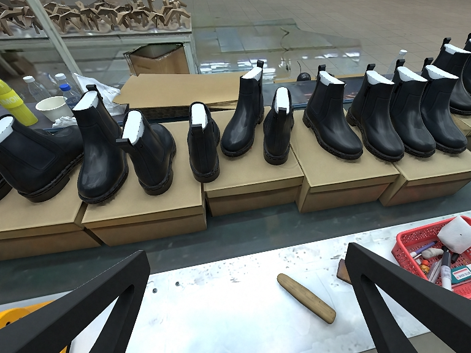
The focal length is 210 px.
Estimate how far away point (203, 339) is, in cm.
41.6
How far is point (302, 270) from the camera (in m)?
0.502
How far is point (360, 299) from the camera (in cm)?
9.6
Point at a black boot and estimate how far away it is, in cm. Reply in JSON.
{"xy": [326, 118], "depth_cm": 59.7}
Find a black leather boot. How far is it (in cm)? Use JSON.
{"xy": [252, 112], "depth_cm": 60.2}
